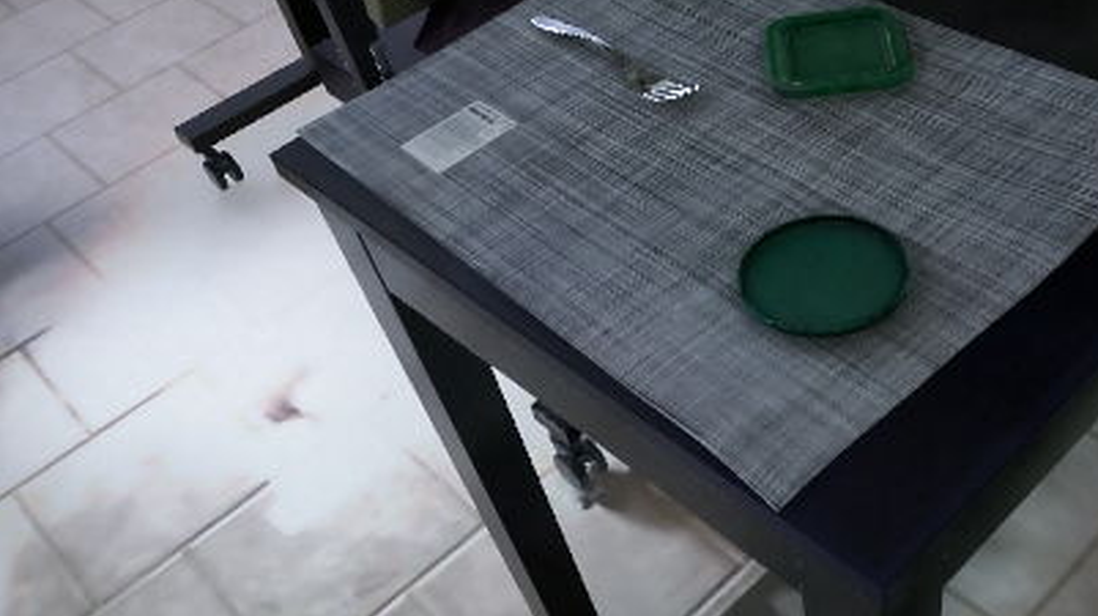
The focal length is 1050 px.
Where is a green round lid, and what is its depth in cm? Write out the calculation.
Location: (800, 277)
Opposite edges: (736, 276), (911, 276)
Size in pixels = 911 − 736 = 175 px
Physical size ≈ 8.8 cm
Distance = focal length × physical size / size in pixels = 1050 × 8.8 / 175 = 52.8 cm
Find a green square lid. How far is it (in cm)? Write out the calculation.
Location: (874, 45)
Opposite edges: (767, 61), (908, 43)
Size in pixels = √((908 − 767)² + (61 − 43)²) = 142 px
Physical size ≈ 8.7 cm
Distance = focal length × physical size / size in pixels = 1050 × 8.7 / 142 = 64.3 cm
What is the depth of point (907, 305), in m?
0.52
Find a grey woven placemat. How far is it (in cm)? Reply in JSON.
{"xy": [995, 193], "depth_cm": 55.9}
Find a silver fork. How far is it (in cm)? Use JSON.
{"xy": [658, 83], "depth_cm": 66.3}
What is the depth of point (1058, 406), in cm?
46.8
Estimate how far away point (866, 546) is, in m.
0.43
